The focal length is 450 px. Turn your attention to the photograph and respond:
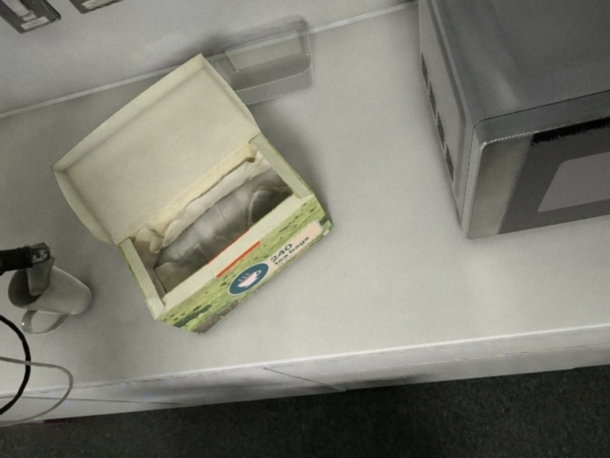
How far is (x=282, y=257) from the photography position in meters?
0.630

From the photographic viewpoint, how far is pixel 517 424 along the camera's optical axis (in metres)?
1.285

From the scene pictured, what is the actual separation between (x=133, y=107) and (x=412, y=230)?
16.61 inches

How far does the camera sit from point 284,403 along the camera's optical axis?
1475mm

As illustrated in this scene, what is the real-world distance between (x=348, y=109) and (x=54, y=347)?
60.9cm

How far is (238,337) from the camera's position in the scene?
0.647 metres

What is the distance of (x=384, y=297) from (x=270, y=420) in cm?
102.8

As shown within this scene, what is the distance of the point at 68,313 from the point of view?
0.708 metres

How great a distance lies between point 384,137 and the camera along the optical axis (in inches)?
27.73

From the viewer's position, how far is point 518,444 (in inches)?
49.86

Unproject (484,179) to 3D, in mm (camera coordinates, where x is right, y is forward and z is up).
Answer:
(175, 439, 48)

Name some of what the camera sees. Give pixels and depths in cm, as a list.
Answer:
- clear plastic tray (245, 67): 82.8 cm
- box (185, 177): 61.7 cm
- mug (69, 298): 68.3 cm

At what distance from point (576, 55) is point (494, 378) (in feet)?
3.846

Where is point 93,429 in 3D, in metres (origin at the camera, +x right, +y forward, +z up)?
(-0.757, 1.617, -0.717)

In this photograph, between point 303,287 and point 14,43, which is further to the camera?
point 14,43

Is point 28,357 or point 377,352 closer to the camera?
point 28,357

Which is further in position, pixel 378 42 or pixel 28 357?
pixel 378 42

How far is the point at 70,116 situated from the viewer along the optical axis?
916 mm
